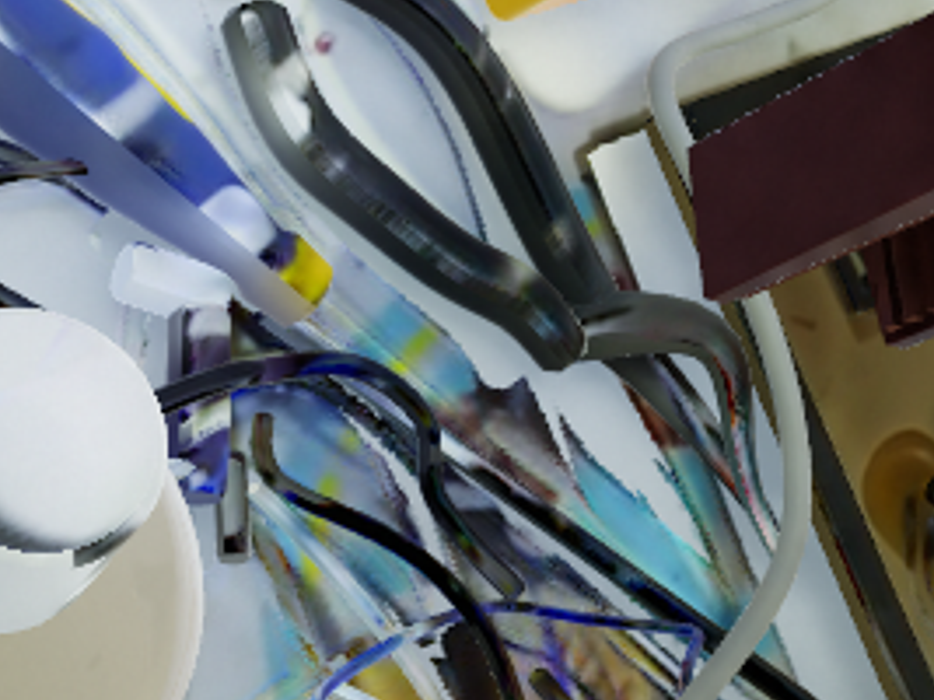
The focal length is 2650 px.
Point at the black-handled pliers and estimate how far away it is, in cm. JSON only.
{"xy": [606, 323], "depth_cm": 55.5}
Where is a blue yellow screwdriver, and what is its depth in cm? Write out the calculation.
Pixel: (12, 61)
Opposite edges: (85, 191), (167, 94)
Span in pixels = √((167 − 85)² + (191 − 94)²) = 127 px
Real span ≈ 2.4 cm
Distance from the camera = focal length × real span / span in pixels = 2650 × 2.4 / 127 = 50.1 cm
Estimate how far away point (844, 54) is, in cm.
62.0
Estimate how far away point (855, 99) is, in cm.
33.4
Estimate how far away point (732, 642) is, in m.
0.53
